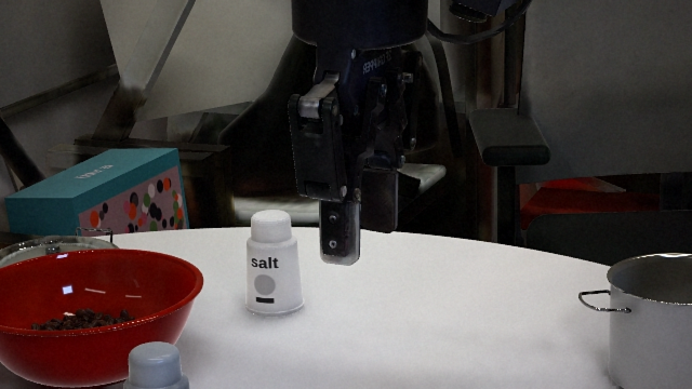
Q1. Between the surface at x=402, y=379 and the white small bottle at x=278, y=290, what's the distance in mm?
A1. 149

Q2. The white small bottle at x=278, y=290 or the surface at x=294, y=7: which one is nearer the camera?
A2. surface at x=294, y=7

Q3. What is the distance between the camera and the surface at x=393, y=7 in mm?
A3. 760

Q4. Give an estimate of the distance between the surface at x=634, y=152 and the surface at x=401, y=266. Give it in mm.
A4. 1066

Q5. Does the camera see the surface at x=402, y=379 at a greater distance than the surface at x=634, y=152? Reply YES or NO.
A5. NO

Q6. Tell me the distance from the camera to the surface at x=401, y=266. Give it in mm.
A6. 1166

Q7. Tell me the distance from the camera to the surface at x=138, y=195. Give it in mm.
A7. 1897

